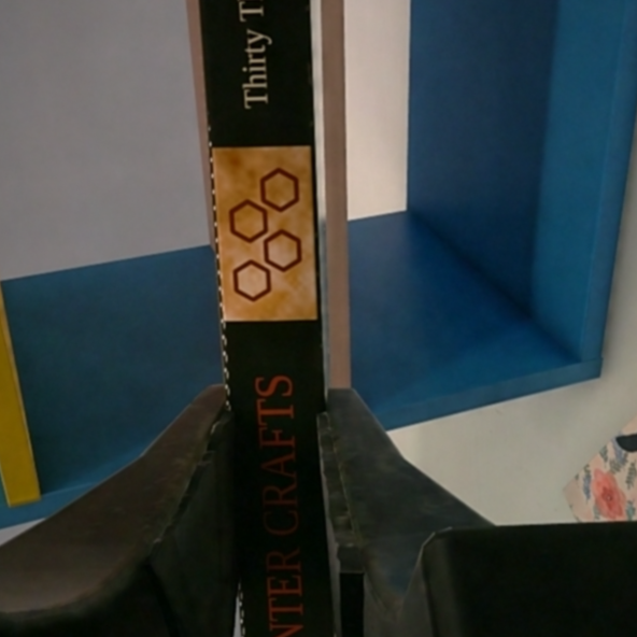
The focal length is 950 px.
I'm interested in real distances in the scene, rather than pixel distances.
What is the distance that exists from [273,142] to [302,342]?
2.7 centimetres

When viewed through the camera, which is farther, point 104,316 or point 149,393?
point 104,316

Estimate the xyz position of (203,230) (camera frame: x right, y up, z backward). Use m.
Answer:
(-0.101, 0.077, -0.838)

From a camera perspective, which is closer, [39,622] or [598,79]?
[39,622]

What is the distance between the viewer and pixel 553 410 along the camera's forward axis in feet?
1.692

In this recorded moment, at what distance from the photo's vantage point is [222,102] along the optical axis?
0.120 metres

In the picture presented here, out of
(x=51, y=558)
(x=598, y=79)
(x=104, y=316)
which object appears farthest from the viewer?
(x=104, y=316)

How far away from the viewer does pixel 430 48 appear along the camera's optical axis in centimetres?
53.9

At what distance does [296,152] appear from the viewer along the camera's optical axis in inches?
4.78

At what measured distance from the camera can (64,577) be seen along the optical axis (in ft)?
0.244

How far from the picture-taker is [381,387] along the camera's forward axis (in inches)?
17.31

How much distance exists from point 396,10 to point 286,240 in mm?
517

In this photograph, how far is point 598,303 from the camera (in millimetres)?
441

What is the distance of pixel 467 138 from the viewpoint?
1.702 ft

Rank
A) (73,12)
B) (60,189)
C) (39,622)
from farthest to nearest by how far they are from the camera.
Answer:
(60,189) → (73,12) → (39,622)

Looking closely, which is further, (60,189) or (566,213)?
(60,189)

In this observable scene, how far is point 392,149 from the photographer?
0.655 metres

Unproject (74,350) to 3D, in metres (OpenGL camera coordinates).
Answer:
(-0.121, -0.016, -0.475)

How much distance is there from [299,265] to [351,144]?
2.023ft

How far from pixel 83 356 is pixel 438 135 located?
0.785 ft

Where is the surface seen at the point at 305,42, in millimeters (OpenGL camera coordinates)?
(-2, 34, -118)

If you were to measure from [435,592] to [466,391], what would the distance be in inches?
16.02

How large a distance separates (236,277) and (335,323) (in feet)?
0.870
